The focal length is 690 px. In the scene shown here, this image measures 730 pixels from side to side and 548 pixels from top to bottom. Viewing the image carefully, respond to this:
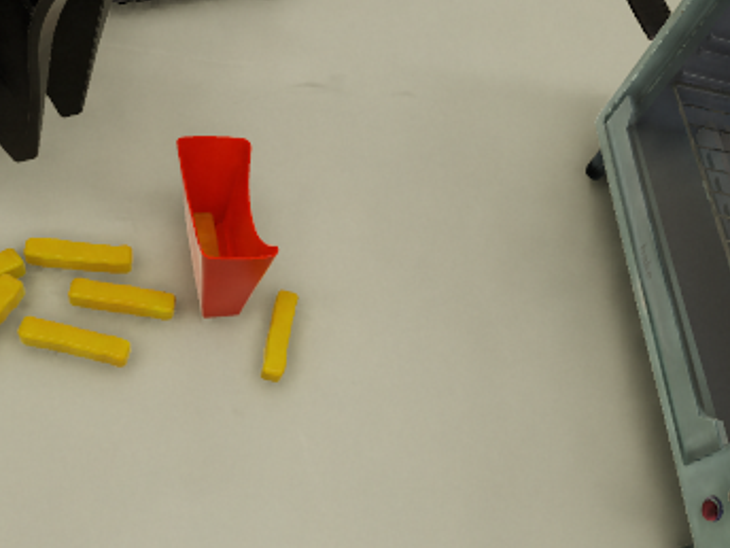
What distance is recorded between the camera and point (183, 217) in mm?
408

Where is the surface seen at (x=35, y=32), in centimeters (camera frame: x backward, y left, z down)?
(-26.5, 12.3, -8.7)

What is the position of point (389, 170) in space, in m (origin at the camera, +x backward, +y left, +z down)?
(-0.472, -0.016, -0.066)

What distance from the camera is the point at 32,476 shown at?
0.310 m

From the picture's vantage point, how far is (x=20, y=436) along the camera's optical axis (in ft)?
1.043

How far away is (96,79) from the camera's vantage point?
447 mm

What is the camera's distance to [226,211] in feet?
1.310

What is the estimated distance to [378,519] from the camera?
341 millimetres

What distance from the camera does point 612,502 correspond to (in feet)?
1.251

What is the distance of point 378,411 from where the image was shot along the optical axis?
0.374 metres

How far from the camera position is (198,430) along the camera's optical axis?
1.121ft

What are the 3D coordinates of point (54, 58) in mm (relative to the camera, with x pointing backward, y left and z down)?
(-339, 148, -100)
